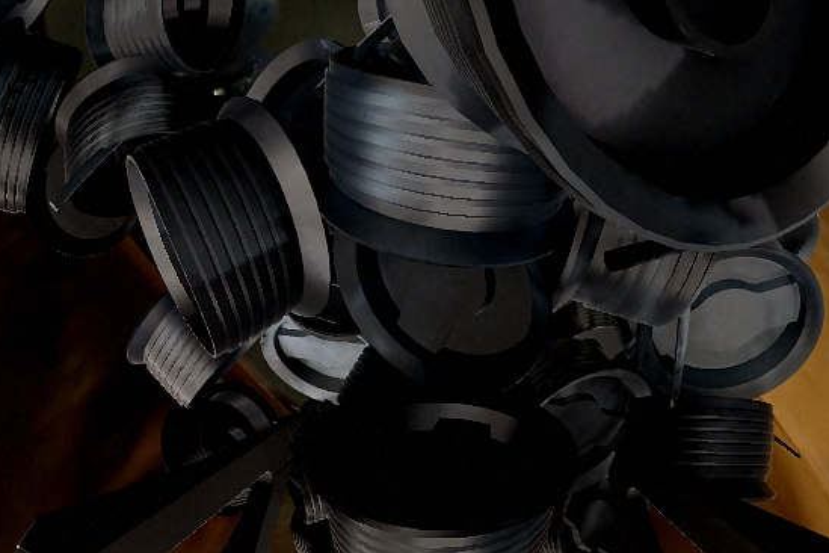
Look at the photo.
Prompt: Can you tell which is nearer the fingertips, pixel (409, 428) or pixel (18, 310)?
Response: pixel (409, 428)

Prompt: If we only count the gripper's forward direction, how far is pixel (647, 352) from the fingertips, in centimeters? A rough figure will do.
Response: around 4 cm

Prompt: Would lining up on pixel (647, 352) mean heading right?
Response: yep

